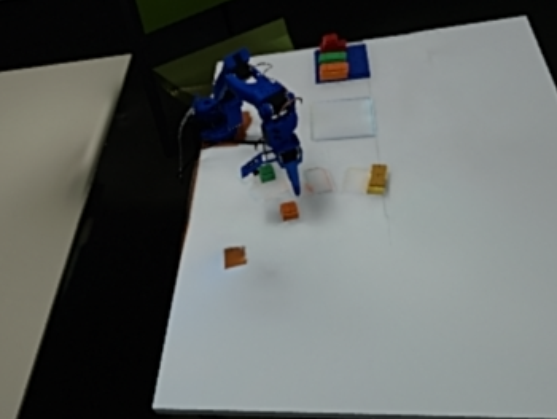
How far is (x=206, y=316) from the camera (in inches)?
32.47

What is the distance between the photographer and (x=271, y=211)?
991 millimetres

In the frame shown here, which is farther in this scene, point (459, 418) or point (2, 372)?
point (2, 372)

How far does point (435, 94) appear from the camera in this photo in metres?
1.199

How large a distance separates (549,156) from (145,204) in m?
1.487

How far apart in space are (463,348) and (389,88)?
67.1cm

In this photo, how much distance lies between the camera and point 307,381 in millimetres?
739

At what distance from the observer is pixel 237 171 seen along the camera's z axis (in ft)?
3.531

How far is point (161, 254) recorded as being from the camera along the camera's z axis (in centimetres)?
184.2

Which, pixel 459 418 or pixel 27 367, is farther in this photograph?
pixel 27 367

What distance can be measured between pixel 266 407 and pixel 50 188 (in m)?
0.803

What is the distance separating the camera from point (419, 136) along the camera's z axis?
43.75 inches

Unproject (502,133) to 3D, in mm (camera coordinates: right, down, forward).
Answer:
(436, -139, 1100)

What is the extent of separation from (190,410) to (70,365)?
1036 millimetres

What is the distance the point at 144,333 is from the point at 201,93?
2.983 feet

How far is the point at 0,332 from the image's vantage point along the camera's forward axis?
2.759 ft

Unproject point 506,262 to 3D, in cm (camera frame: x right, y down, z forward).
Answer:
(37.8, 10.2, 88.6)

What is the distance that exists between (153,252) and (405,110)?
1111 millimetres

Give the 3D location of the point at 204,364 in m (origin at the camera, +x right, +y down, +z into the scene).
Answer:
(-0.129, 0.270, 0.760)

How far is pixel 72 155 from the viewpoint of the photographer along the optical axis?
1203 millimetres
